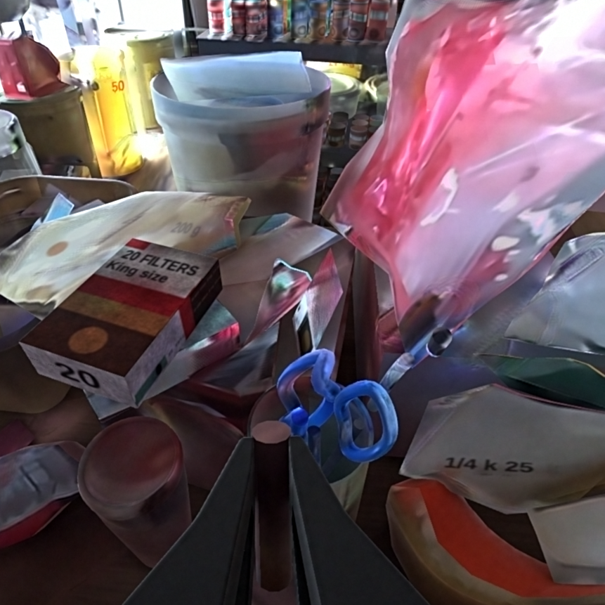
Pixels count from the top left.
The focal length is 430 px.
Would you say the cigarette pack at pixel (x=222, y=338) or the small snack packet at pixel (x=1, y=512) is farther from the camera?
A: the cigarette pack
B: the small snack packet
B
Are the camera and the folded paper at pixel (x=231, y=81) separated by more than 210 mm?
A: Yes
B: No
A
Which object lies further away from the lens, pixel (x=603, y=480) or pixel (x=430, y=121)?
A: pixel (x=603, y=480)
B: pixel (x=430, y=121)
B
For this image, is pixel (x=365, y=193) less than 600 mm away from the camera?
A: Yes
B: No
A
